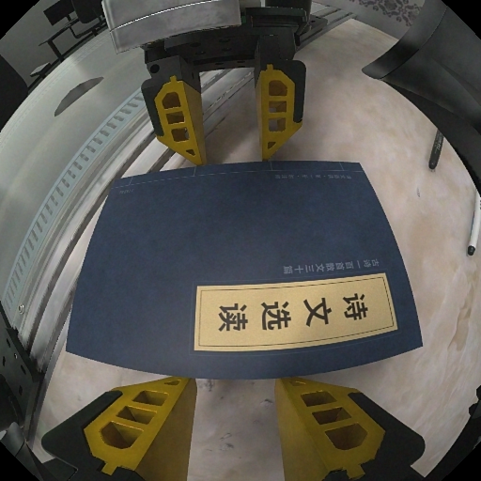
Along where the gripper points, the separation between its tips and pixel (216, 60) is 6.7 centimetres.
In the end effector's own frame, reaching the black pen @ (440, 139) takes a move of 20.9 centimetres right, 15.7 centimetres up and 8.5 centimetres forward.
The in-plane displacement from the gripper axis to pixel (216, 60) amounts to 1.5 centimetres left and 18.2 centimetres up.
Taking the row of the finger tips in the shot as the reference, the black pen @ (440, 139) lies above it.
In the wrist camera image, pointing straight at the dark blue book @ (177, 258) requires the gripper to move up.
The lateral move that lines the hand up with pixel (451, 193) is 20.6 centimetres right.
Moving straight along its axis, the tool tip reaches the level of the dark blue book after 3.0 centimetres.
